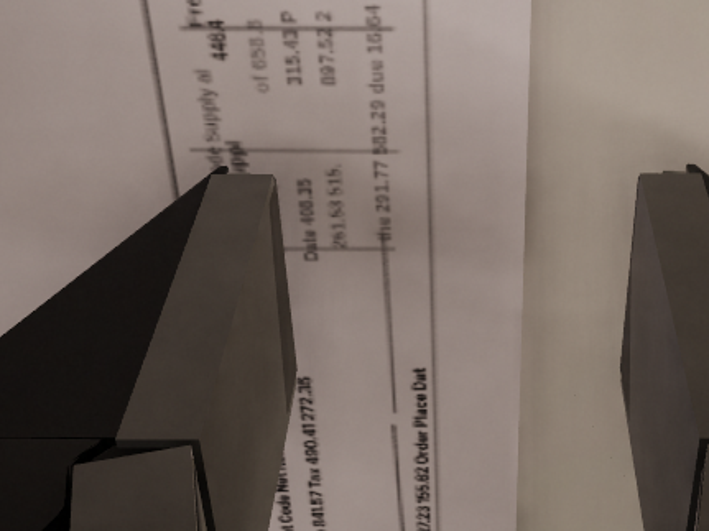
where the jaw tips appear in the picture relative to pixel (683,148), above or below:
below
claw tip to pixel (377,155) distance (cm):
2.1
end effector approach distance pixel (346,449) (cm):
1.8
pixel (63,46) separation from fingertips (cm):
5.0
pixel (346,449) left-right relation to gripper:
left
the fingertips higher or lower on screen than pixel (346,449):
higher
